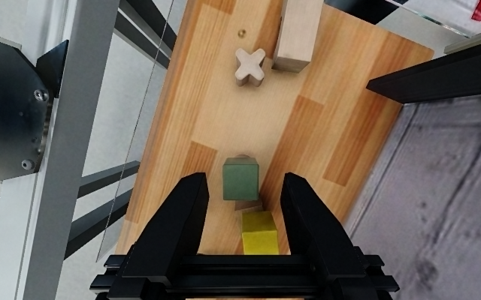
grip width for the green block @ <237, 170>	3 cm
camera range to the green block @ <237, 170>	11 cm
